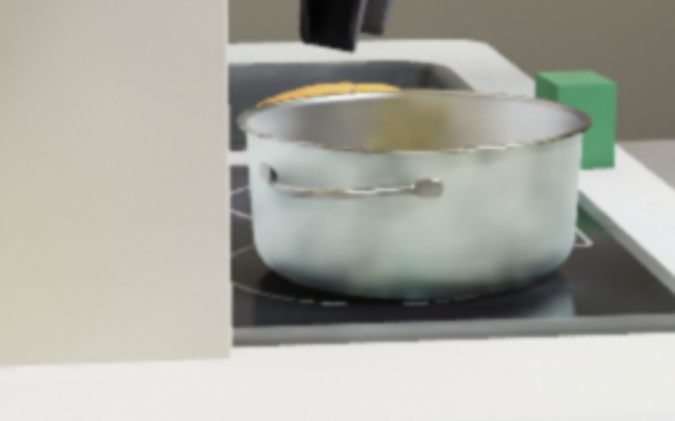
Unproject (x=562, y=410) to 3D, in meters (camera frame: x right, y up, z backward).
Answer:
(0.063, -0.056, -0.617)

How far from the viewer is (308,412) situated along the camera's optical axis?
61.6 cm

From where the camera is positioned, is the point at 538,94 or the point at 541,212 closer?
the point at 541,212

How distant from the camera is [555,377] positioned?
648 mm

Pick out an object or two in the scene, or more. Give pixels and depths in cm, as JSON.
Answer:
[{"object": "silver metal pot", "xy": [431, 203], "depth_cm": 70.4}]

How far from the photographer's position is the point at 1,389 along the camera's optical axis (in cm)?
63.8

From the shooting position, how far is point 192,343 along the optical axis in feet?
2.19

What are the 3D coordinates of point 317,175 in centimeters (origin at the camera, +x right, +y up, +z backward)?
(-0.6, 1.1, -71.1)

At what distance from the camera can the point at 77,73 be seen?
64.5cm

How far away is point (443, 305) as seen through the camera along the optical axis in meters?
0.71

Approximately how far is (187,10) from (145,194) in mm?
56

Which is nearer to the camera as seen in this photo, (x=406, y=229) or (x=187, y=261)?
(x=187, y=261)

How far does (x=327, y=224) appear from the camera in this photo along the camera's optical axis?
714 millimetres

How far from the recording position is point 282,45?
1345 millimetres

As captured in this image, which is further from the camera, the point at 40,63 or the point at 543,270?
the point at 543,270

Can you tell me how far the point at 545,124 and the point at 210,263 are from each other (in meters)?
0.17

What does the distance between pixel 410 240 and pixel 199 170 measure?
3.36 inches

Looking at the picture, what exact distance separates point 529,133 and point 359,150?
0.11 meters
